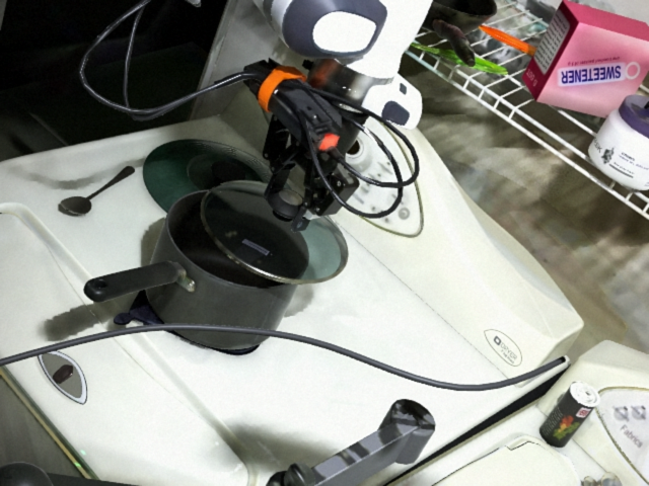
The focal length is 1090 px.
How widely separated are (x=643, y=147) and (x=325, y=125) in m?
0.480

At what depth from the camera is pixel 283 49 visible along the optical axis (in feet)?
7.066

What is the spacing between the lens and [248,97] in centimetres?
177.4

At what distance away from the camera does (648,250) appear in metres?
1.848

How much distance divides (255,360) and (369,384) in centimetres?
15.6

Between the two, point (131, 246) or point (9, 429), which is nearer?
point (9, 429)

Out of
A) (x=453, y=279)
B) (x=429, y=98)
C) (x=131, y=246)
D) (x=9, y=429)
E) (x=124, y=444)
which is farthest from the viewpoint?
(x=429, y=98)

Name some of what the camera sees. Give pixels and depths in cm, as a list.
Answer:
- pink sweetener box (588, 78): 151.5 cm
- white jar (615, 143): 140.2 cm
- metal spoon (82, 208): 147.8 cm
- dark cylindrical container (567, 418): 141.6 cm

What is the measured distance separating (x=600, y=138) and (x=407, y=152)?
1.053 ft

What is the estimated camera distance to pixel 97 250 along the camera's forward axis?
1426 millimetres

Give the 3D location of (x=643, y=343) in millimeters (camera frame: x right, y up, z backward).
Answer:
(558, -176, -1908)

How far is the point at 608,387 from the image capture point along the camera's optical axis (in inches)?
57.48

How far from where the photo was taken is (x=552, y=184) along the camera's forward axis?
6.275 feet

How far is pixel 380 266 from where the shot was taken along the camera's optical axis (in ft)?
5.340

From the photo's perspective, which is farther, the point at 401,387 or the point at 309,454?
the point at 401,387

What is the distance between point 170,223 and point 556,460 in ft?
1.921

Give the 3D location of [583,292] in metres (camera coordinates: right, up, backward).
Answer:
(0.462, -0.088, -1.943)

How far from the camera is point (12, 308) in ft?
4.493
